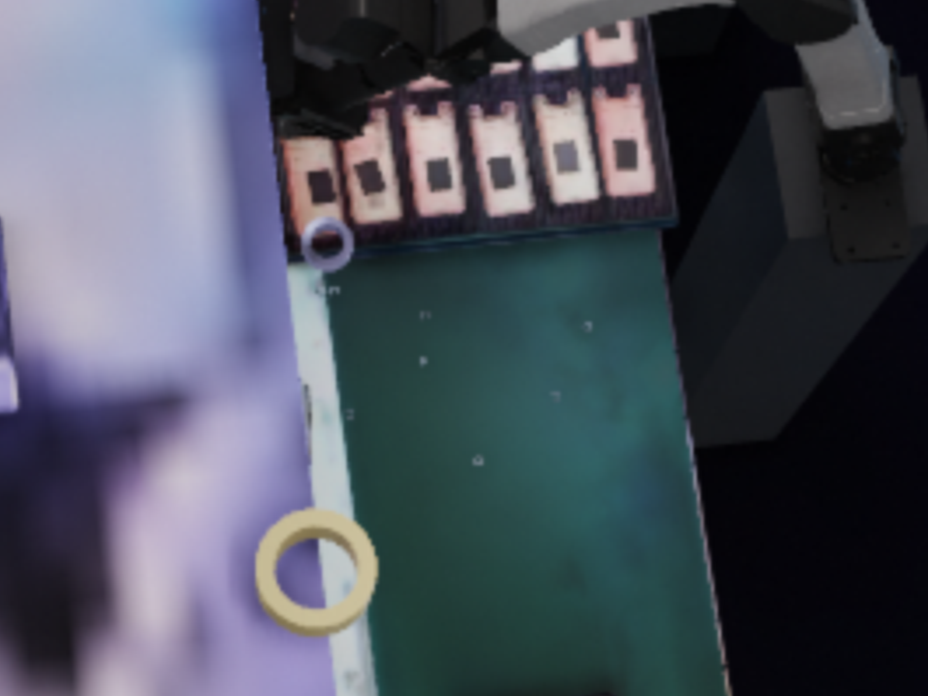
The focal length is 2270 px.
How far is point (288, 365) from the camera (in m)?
1.465
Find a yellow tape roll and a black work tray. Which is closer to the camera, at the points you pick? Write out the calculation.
Yellow tape roll: at (295, 526), depth ≈ 140.6 cm
Black work tray: at (639, 211), depth ≈ 198.8 cm
Comparison: 140.6 < 198.8
Closer to the camera: yellow tape roll
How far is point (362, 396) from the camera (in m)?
1.953
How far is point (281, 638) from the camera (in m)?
1.429
